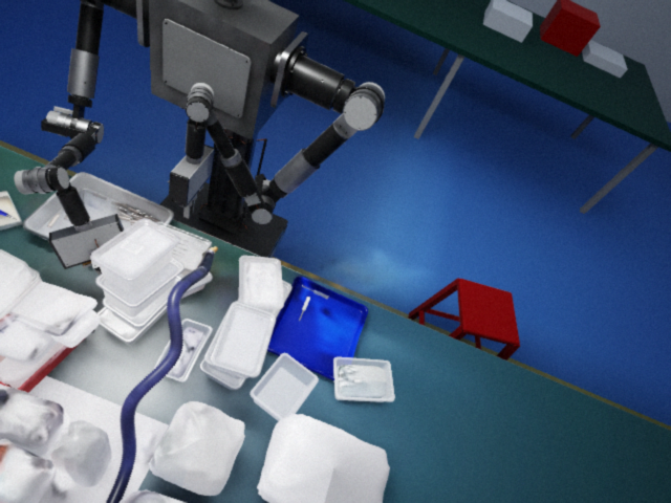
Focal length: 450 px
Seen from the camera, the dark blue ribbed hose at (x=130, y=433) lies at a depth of 97cm.
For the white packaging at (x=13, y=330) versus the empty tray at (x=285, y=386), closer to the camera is the white packaging.
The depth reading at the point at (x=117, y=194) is 136cm.
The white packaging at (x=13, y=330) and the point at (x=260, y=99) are 76cm apart.
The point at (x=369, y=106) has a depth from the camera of 107cm.
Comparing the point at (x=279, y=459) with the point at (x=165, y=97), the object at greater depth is the point at (x=165, y=97).
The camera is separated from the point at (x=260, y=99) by 112cm.
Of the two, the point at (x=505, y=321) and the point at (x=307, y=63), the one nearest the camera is the point at (x=307, y=63).
